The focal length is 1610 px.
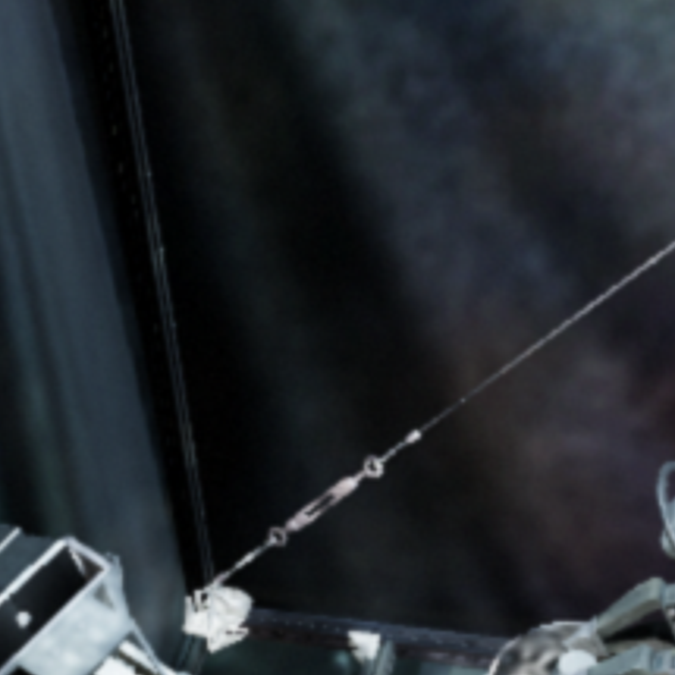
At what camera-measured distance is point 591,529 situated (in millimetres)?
1245

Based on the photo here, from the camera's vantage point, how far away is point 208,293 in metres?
1.201

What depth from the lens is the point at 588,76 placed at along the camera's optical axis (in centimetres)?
102.6

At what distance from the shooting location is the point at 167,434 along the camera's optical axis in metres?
1.267

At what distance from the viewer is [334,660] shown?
1360 millimetres

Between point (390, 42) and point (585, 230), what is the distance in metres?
0.180

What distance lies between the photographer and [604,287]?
1.113 m

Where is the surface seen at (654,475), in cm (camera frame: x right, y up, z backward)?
(23.3, -10.2, -119.9)

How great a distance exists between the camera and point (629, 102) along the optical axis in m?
1.029

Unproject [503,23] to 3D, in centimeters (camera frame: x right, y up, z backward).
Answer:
(10.0, 19.0, -101.8)

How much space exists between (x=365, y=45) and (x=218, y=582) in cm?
50.6

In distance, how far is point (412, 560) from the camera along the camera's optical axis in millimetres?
1314

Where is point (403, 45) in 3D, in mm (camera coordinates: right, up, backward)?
(40, 182, -1043)

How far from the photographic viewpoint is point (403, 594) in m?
1.341
